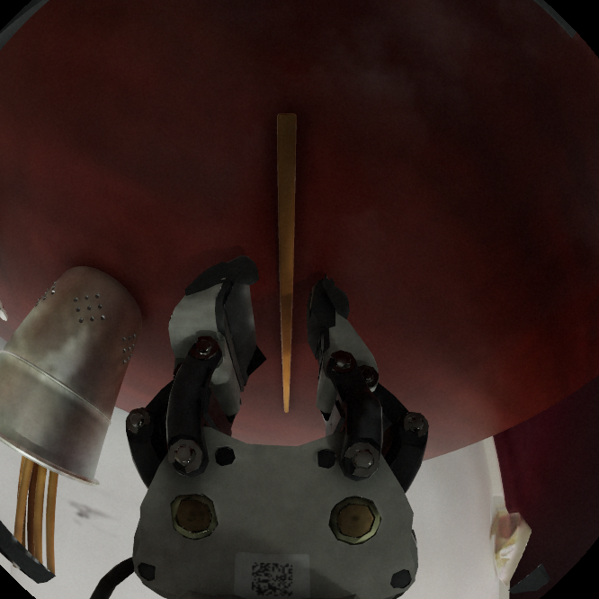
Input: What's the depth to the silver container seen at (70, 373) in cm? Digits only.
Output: 8.9
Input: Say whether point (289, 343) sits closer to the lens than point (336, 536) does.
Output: No
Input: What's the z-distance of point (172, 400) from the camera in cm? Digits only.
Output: 6.3
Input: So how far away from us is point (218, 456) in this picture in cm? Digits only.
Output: 5.9
